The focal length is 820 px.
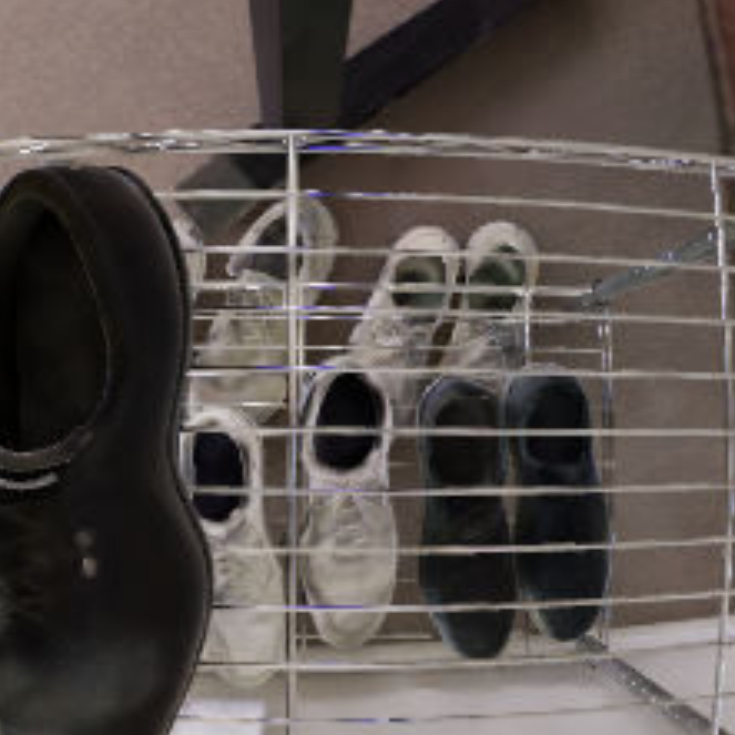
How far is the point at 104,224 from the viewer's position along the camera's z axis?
322mm

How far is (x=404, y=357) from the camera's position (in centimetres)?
92.7

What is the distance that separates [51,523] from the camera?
0.997ft

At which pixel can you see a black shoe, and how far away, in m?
[54, 307], 0.366 m

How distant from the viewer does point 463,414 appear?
2.671 feet

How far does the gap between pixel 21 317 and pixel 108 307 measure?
66 mm

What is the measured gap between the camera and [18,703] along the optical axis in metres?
0.32

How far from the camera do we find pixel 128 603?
332 millimetres

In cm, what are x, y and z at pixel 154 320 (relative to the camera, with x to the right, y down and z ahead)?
(-9.2, -2.1, 34.9)

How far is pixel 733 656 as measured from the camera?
2.806 ft

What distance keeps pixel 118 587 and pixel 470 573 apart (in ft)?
1.62

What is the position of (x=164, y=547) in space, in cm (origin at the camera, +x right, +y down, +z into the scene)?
(-8.7, 7.8, 34.2)

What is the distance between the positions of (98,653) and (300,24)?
51.8cm

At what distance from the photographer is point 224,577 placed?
28.86 inches
